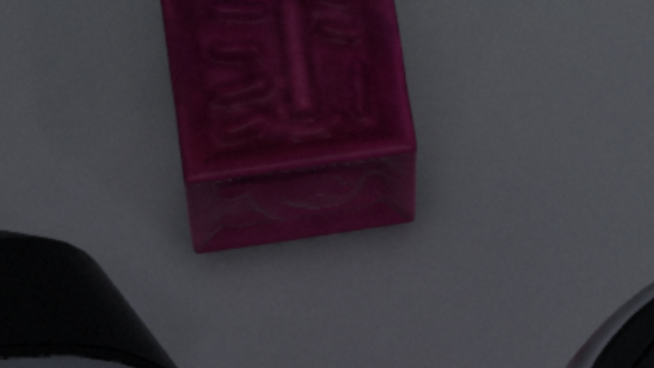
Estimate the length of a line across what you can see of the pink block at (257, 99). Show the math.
Actual size ≈ 5.3 cm
Edge pixels: (175, 111), (405, 79)
Size in pixels = √((405 − 175)² + (111 − 79)²) = 232 px
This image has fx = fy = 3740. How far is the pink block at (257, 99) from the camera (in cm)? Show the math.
Depth = focal length × actual size ÷ size in pixels = 3740 × 5.3 ÷ 232 = 85.4 cm
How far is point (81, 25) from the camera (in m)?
0.919
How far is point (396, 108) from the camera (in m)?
0.858
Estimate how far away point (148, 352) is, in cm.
49.8
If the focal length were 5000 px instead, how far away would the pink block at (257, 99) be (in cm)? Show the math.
Depth = focal length × actual size ÷ size in pixels = 5000 × 5.3 ÷ 232 = 114.2 cm
